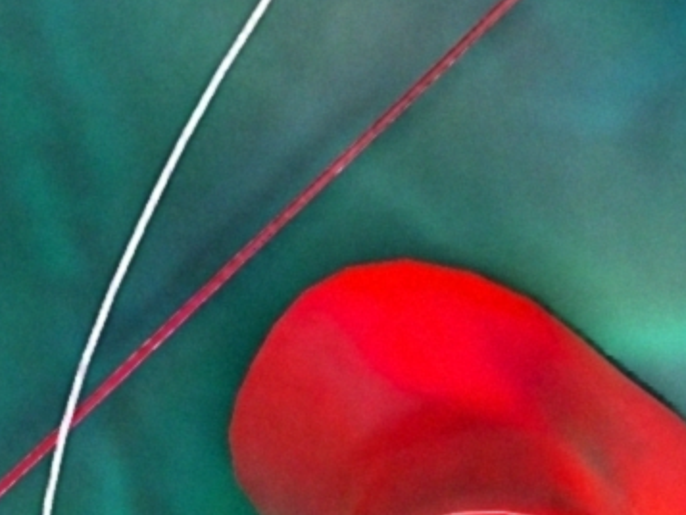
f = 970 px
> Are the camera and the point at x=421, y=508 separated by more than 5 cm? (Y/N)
Y.
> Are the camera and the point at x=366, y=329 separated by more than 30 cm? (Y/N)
N.
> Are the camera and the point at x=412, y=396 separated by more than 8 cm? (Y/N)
Y.
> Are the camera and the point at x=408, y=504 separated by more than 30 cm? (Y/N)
N.
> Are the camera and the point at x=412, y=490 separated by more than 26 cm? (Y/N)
N.
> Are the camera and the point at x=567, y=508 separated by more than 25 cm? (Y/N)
N.
